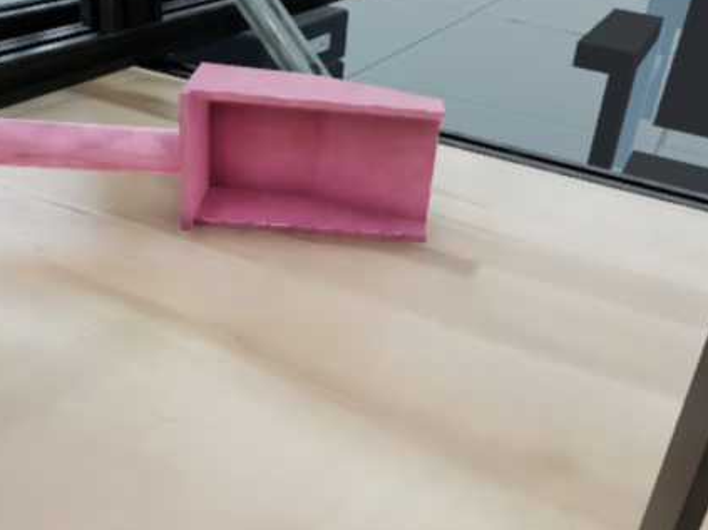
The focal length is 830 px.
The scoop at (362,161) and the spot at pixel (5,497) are 16.4 cm apart.
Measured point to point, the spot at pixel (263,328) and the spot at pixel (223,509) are 6.9 cm apart.
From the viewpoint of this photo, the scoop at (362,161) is 29.4 cm away.
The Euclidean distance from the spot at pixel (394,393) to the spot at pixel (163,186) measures 14.1 cm.
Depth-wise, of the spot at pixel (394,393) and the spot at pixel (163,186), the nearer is the spot at pixel (394,393).
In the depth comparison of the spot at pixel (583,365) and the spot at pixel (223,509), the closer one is the spot at pixel (223,509).
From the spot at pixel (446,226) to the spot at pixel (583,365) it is 8.8 cm.
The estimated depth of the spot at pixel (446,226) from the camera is 30.4 cm.
